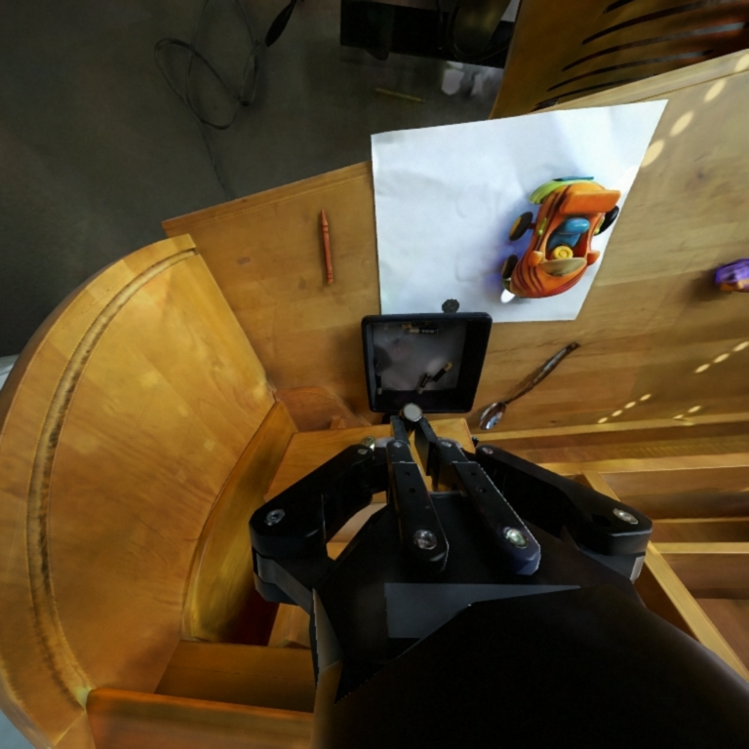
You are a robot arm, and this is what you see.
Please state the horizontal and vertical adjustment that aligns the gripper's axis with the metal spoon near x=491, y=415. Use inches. Aligning the claw with the metal spoon near x=491, y=415 in the gripper frame takes 8.1 in to the right and 4.0 in down.
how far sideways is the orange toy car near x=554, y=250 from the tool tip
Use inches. Measured sideways from the fingers, the position of the orange toy car near x=554, y=250 is 7.0 in to the right.
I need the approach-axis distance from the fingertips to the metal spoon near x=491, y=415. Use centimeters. Along the gripper's pointing direction, the metal spoon near x=491, y=415 lies ahead of the fingertips by 26.6 cm.
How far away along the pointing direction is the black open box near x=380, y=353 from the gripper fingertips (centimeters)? Ignoring sideways offset, the black open box near x=380, y=353 is ahead of the fingertips along the gripper's pointing direction by 23.8 cm.
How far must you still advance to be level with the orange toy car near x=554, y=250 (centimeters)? Along the gripper's pointing direction, the orange toy car near x=554, y=250 lies ahead of the fingertips by 12.6 cm.
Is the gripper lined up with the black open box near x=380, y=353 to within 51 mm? Yes.
